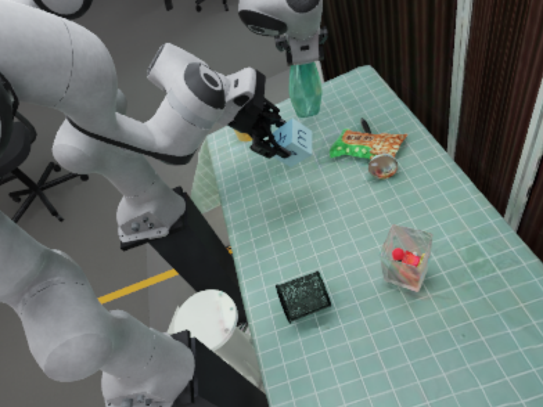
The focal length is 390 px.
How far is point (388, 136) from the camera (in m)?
1.039
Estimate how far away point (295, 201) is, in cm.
106.6
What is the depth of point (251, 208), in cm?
110.4
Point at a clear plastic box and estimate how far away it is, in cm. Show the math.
Location: (392, 276)
Opposite edges: (395, 285), (414, 228)
Apparent size = √((414 − 395)² + (285 − 228)²) = 60 px
Physical size ≈ 12.7 cm
Depth = focal length × physical size / apparent size = 390 × 12.7 / 60 = 82.5 cm
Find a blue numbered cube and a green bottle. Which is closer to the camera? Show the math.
Blue numbered cube: at (286, 139), depth ≈ 89.1 cm
Green bottle: at (299, 92), depth ≈ 111.6 cm
Compare the depths: 89.1 < 111.6
Closer to the camera: blue numbered cube
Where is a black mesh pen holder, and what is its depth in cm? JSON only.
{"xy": [295, 314], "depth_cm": 81.9}
